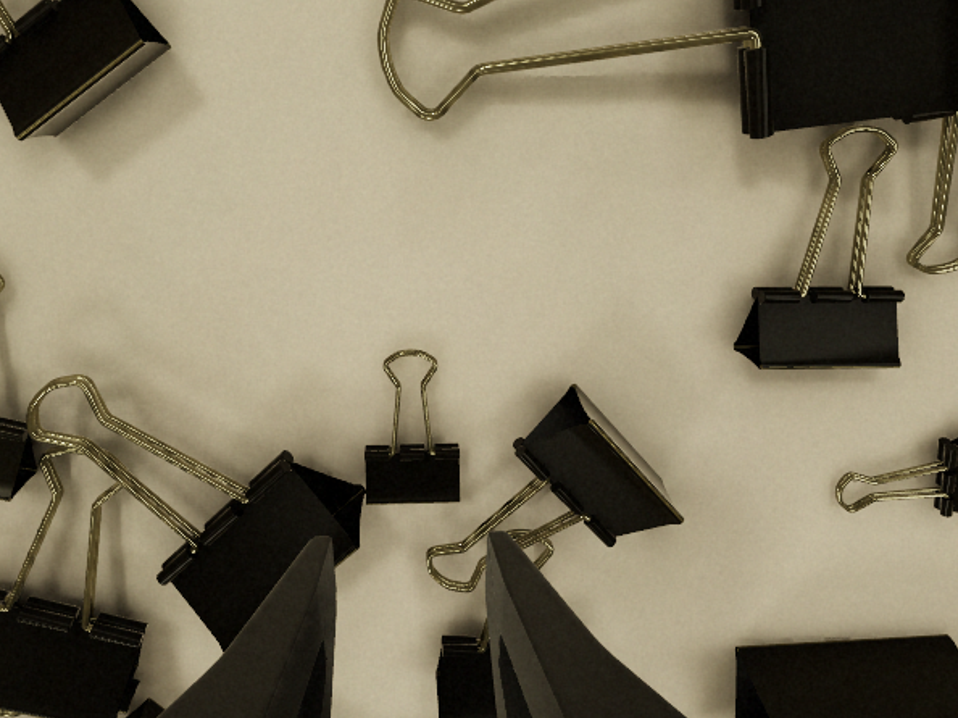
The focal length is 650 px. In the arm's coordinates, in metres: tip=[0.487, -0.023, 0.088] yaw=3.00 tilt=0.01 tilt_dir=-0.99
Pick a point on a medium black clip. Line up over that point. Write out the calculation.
Medium black clip: pixel (60, 87)
Spot straight below the gripper: (408, 454)
Error right in the image ≈ -0.050 m
Error up in the image ≈ 0.071 m
Image right, in the arm's axes = (cos(yaw), sin(yaw)) = (cos(3.00), sin(3.00)) = (-0.990, 0.141)
Image up, in the arm's axes = (-sin(yaw), cos(yaw)) = (-0.141, -0.990)
Move = error right × image right + error up × image up = -0.050 × (-0.990, 0.141) + 0.071 × (-0.141, -0.990) = (0.039, -0.077) m
New position = tip + move = (0.487, -0.023) + (0.039, -0.077) = (0.526, -0.100) m
Length of the move = √(0.039² + (-0.077)²) = 0.086 m
Lined up before the move (within 0.02 m)? 0.086 ≥ 0.02, so no
